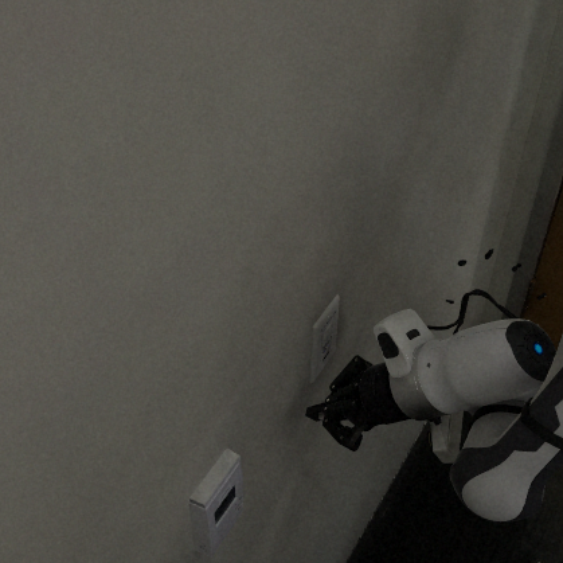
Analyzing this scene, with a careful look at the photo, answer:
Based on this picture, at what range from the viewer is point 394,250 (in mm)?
1414

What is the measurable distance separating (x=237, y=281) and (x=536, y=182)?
4.892ft

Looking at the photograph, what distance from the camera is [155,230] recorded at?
0.719 m

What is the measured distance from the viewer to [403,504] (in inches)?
89.61

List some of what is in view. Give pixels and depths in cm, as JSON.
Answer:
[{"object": "light switch", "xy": [329, 328], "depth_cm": 122.4}, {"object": "thermostat", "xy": [207, 520], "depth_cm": 100.8}]

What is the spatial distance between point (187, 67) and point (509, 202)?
1724 millimetres

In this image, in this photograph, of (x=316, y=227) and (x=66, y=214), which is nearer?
(x=66, y=214)

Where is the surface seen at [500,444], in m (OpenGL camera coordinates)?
(0.221, -0.164, -0.875)

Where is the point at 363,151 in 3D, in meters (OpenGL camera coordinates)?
(0.103, 0.163, -1.107)

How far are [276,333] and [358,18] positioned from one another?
1.217 ft

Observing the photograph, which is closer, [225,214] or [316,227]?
[225,214]

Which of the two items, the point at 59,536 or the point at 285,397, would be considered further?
the point at 285,397

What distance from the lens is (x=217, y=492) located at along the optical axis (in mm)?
1011

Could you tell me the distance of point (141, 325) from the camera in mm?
754

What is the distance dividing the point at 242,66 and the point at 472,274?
150.3 centimetres

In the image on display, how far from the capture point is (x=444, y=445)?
1.039 m

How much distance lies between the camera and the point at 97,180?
624 mm

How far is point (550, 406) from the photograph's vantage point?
0.822 metres
